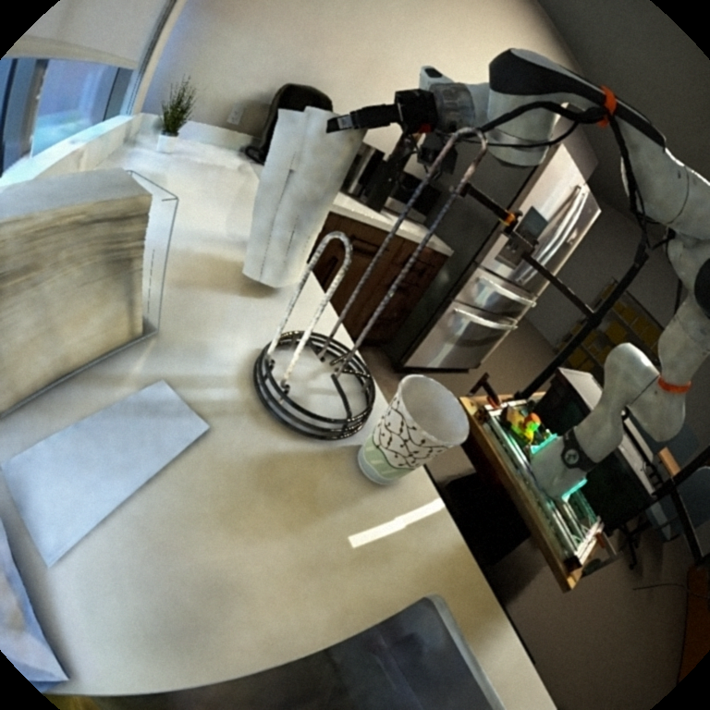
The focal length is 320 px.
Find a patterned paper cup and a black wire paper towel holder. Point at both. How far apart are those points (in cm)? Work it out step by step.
Patterned paper cup: at (418, 411), depth ≈ 36.2 cm
Black wire paper towel holder: at (259, 361), depth ≈ 37.4 cm
Gap across the image ≈ 19.9 cm
Depth gap = 37.4 - 36.2 = 1.2 cm
Total distance = √(gap across the image² + depth gap²) = √(19.9² + 1.2²) = 19.9 cm
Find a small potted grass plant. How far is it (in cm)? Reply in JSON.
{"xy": [168, 141], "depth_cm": 86.6}
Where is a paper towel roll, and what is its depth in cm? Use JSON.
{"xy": [316, 180], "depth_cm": 40.2}
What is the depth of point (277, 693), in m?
0.220
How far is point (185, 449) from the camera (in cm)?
26.7
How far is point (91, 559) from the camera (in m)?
0.149
